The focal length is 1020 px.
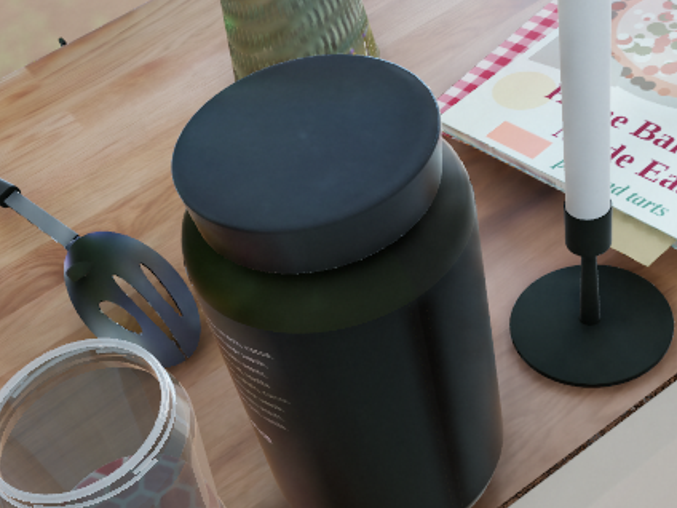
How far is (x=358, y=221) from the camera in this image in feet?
1.244

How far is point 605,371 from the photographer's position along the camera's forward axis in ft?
1.919

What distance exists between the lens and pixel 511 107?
0.722 meters

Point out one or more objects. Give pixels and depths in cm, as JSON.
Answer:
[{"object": "large black protein powder tub", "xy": [407, 376], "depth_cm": 43.2}, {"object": "candle holder", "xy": [561, 309], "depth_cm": 62.1}, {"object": "clear jar", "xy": [138, 494], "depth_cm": 37.6}]

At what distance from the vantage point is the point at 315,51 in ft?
2.597

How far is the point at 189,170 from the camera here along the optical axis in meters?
0.414

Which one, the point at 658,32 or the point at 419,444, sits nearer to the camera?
the point at 419,444

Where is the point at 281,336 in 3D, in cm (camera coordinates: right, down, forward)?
(-2.3, 3.3, 40.8)

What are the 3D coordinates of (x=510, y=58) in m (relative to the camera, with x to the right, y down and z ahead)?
(0.131, -0.149, 0.782)

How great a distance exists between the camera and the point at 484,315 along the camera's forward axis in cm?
46.7

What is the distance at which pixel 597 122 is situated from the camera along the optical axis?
495mm

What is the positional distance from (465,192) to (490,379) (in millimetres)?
112

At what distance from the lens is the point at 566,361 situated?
59.4cm

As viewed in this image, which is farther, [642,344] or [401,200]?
[642,344]

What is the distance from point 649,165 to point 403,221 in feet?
1.034

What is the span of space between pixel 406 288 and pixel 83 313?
1.047ft

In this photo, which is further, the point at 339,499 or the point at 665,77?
the point at 665,77
